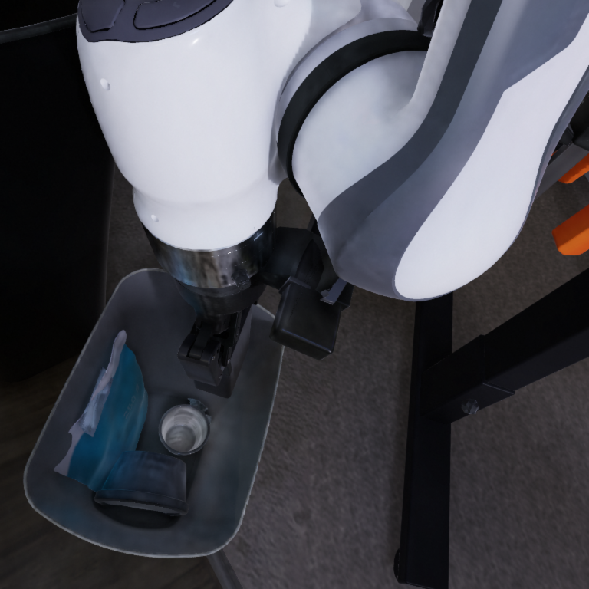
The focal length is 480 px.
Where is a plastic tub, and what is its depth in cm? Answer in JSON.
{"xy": [165, 488], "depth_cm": 62.0}
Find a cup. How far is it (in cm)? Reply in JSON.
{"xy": [189, 435], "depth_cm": 75.0}
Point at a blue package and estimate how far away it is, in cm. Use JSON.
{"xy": [102, 448], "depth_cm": 57.7}
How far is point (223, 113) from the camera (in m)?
0.200
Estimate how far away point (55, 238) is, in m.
0.481
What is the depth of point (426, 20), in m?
0.187
